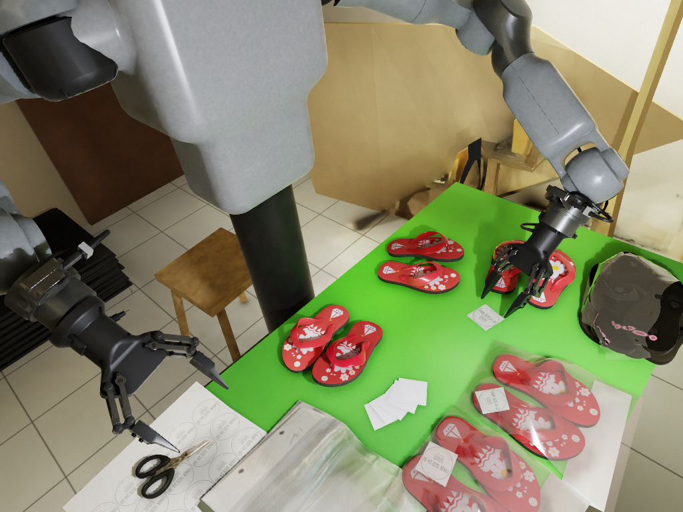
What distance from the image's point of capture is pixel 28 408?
1.697 meters

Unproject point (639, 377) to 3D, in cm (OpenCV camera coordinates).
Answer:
(49.7, 20.2, 75.5)

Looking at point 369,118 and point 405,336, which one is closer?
point 405,336

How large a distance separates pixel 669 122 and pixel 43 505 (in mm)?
2165

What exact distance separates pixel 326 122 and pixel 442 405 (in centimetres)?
158.9

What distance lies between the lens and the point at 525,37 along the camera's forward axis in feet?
2.680

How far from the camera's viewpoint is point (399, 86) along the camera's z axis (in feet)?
5.591

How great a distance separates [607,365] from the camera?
2.550 feet

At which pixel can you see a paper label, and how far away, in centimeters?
(483,313), 88.4 centimeters

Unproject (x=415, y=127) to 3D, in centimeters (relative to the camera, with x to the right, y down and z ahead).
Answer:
(29.6, -51.9, 182.3)

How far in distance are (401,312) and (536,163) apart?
3.038ft

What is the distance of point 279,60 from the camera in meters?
0.655

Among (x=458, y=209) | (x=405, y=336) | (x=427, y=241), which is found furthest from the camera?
(x=458, y=209)

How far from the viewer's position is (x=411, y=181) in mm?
2080

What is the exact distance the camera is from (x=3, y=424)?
1657mm

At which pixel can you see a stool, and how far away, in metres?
(193,271), 1.537 metres

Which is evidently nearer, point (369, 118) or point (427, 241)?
point (427, 241)

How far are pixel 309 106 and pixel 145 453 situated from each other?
5.435ft

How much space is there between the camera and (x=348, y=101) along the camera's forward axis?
1.893 m
